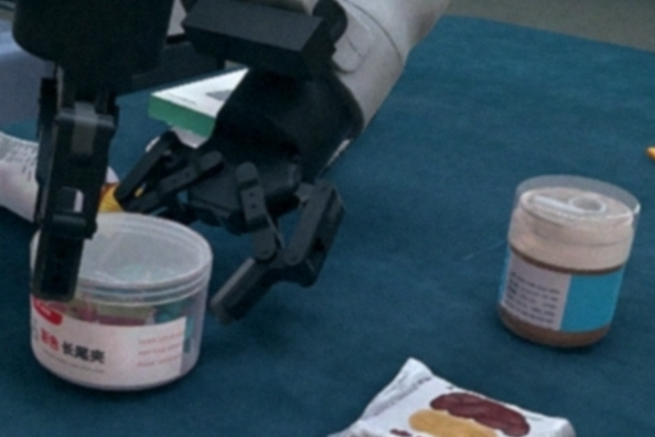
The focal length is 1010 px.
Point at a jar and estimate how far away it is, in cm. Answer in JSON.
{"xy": [529, 311], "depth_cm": 60.8}
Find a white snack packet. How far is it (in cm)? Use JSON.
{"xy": [466, 434], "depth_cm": 48.7}
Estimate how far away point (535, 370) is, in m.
0.590
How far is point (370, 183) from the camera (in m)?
0.849
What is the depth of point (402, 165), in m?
0.891
